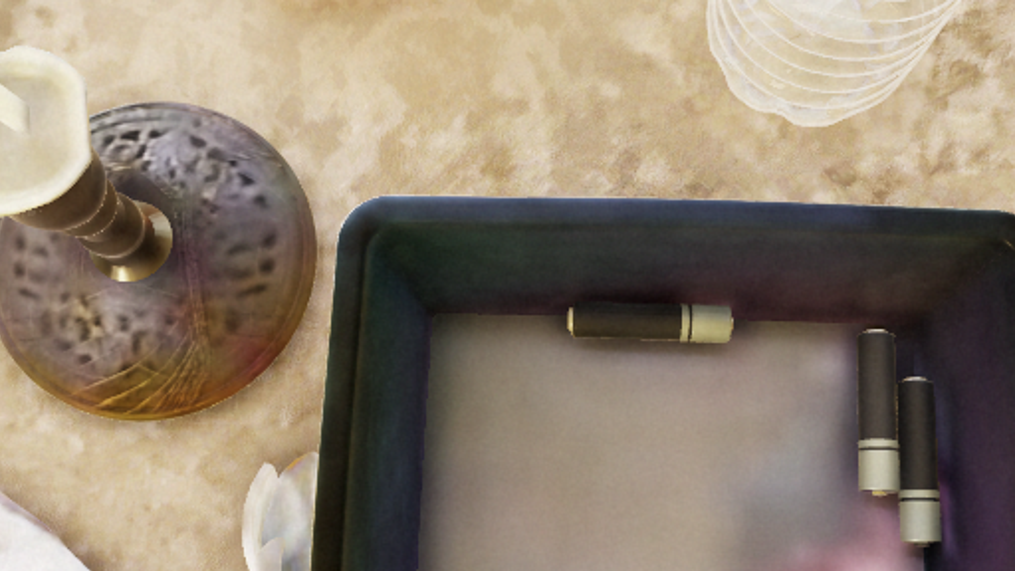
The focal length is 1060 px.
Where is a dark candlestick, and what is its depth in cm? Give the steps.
Location: (187, 205)
Endpoints: (40, 388), (271, 143)
Apparent size = √((271 − 40)² + (388 − 143)²) = 337 px
Real size ≈ 9.4 cm
Distance from the camera = focal length × real size / apparent size = 1060 × 9.4 / 337 = 29.6 cm
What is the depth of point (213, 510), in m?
0.291
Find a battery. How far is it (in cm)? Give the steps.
Location: (912, 518)
Endpoints: (913, 376), (921, 546)
Apparent size = √((921 − 913)² + (546 − 376)²) = 170 px
Real size ≈ 4.5 cm
Distance from the camera = focal length × real size / apparent size = 1060 × 4.5 / 170 = 28.1 cm
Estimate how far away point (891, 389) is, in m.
0.282
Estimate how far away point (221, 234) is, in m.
0.293
